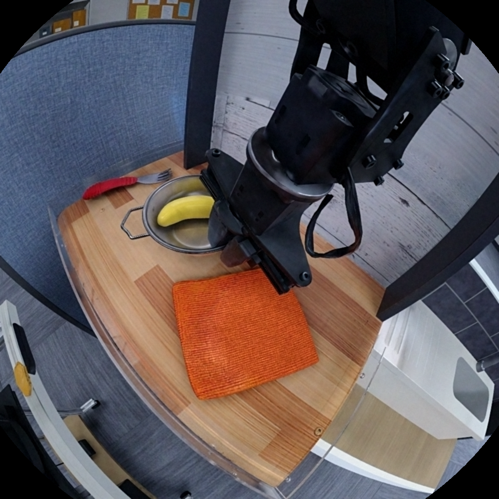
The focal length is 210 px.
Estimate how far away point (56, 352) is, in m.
0.514
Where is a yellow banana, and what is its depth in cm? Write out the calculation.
Pixel: (198, 208)
Opposite edges: (183, 197), (187, 218)
Size in the image = sqrt((187 - 183)^2 + (218 - 197)^2) = 21 px
Actual size: about 2.0 cm
Depth = focal length * actual size / size in the image = 210 * 2.0 / 21 = 20.0 cm
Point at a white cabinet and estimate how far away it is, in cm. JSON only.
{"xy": [353, 464], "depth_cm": 16.9}
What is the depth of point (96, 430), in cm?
39.5
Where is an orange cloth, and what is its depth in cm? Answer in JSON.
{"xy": [242, 322], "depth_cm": 17.3}
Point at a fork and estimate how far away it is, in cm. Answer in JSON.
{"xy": [95, 188], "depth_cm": 22.5}
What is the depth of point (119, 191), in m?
0.249
